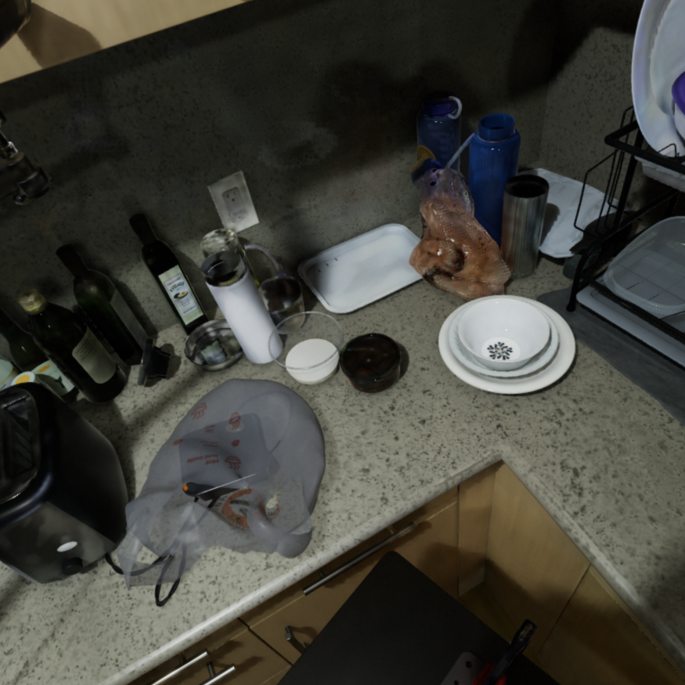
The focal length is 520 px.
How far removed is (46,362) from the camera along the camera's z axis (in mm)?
947

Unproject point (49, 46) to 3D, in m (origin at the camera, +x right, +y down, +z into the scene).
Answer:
(-0.272, -0.274, 0.497)

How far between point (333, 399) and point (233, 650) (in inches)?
17.79

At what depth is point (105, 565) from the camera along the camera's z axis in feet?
2.545

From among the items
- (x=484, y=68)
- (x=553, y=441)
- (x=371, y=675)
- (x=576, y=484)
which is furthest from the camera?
(x=484, y=68)

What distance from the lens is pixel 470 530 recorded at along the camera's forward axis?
1.049 m

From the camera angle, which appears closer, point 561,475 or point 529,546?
point 561,475

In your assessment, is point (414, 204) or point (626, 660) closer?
point (626, 660)

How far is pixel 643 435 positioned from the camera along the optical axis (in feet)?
2.529

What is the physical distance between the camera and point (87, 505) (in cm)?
72.6

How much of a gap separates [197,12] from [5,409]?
0.609 metres

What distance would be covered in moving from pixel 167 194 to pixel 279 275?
0.823 feet

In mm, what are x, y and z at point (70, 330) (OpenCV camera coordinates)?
(-457, -19, 879)

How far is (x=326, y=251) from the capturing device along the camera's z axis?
117.2 cm

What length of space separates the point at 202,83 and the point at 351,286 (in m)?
0.459

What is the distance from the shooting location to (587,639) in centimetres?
88.1

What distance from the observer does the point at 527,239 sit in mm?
963
